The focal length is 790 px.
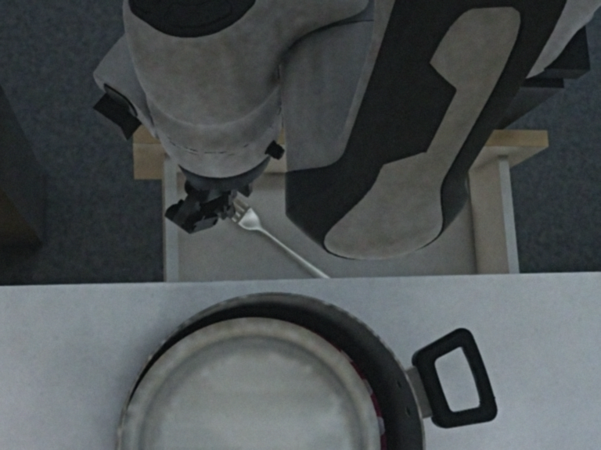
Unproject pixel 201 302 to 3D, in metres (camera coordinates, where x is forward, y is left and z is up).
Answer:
(0.719, 0.090, -0.071)

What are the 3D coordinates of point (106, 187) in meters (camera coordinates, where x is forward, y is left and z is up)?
(1.580, 0.389, 0.075)

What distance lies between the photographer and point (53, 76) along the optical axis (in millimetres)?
1600

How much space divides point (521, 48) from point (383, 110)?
6.0cm

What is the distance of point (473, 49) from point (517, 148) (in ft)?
1.973

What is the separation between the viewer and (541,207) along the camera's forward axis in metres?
1.762

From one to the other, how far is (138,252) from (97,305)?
88.0cm

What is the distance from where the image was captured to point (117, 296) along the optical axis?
0.705m

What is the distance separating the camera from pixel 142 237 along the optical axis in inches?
62.06

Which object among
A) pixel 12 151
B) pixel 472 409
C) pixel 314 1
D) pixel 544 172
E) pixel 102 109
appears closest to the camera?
pixel 314 1

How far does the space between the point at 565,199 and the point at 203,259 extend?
1144mm

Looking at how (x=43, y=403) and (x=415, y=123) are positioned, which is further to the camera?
(x=43, y=403)

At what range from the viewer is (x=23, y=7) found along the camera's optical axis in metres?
1.614

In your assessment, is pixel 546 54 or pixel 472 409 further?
pixel 546 54

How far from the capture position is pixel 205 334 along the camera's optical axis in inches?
27.00

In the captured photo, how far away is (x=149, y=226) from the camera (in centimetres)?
158.3

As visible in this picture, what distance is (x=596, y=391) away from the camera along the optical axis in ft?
2.557
